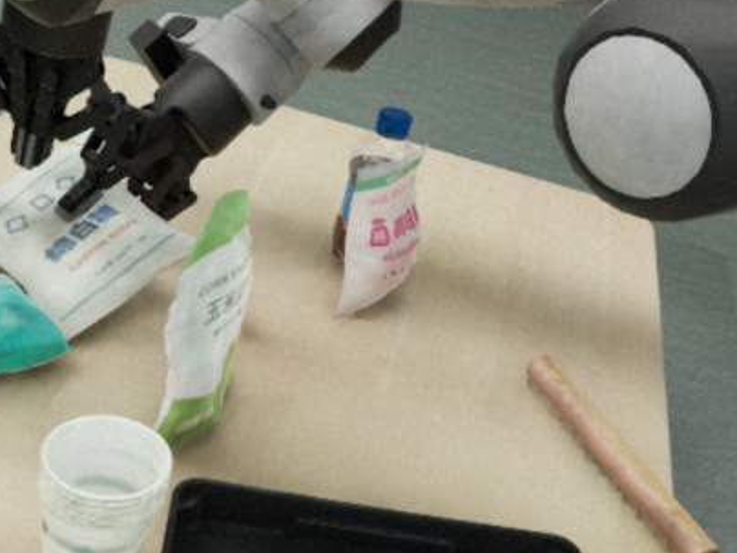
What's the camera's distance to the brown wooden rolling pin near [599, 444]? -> 39.2 in.
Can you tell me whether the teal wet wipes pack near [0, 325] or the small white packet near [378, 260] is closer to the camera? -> The teal wet wipes pack is in front.
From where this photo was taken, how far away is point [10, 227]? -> Point [10, 227] sits about 40.9 in away.
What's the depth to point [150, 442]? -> 29.9 in or so.
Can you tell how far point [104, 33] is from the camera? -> Roughly 35.7 in.
